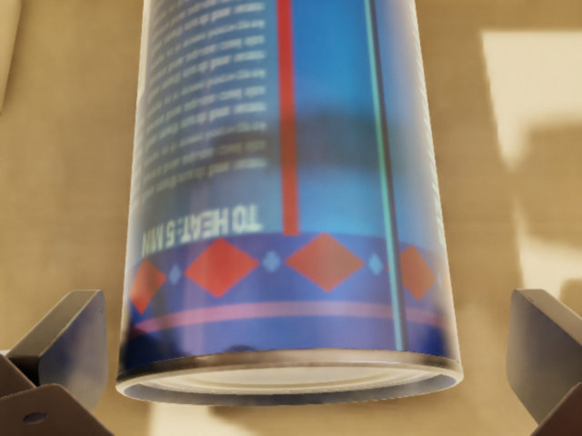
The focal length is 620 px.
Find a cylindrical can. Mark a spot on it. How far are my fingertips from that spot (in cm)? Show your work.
Where the fingertips would meet: at (304, 309), depth ≈ 14.8 cm
Cylindrical can: at (306, 266), depth ≈ 10.9 cm
Ahead = object depth - fingertip depth = 10.9 - 14.8 = -3.9 cm
Right of the fingertips ≈ 0.0 cm
Down from the fingertips ≈ -1.3 cm
Total distance = √(ahead² + right² + down²) = √((-3.9)² + 0.0² + (-1.3)²) = 4.1 cm
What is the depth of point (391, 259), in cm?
11.5
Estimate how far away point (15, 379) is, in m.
0.083
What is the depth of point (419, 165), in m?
0.131
